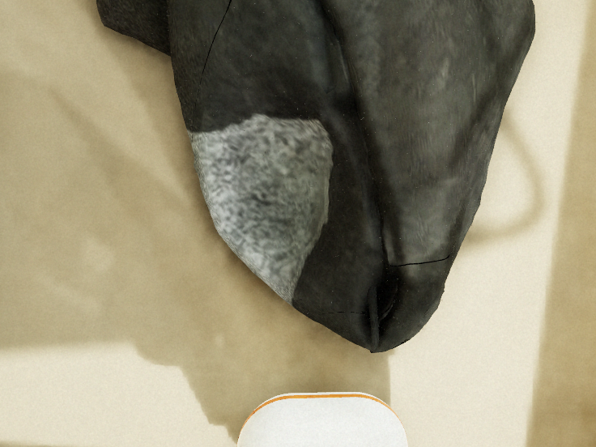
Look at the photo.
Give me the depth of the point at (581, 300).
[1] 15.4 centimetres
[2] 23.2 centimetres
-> [1]
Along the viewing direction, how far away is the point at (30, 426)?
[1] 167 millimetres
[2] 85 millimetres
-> [1]
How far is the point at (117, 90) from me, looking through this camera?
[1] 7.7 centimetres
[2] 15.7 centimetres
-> [2]
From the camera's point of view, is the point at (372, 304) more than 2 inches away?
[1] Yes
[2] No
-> [1]
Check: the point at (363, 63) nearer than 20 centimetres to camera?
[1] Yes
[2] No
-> [1]
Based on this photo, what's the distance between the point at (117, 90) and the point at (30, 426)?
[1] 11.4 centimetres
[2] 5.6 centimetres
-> [1]
